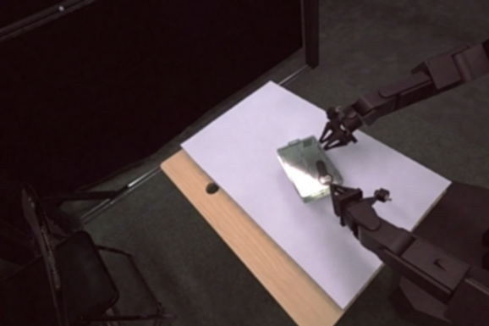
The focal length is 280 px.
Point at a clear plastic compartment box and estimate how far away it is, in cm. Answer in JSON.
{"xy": [315, 164], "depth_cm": 82.9}
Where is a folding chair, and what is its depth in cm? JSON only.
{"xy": [43, 296], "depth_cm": 102.2}
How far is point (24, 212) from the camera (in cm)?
100.9
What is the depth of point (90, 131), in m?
1.569
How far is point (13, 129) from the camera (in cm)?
140.4
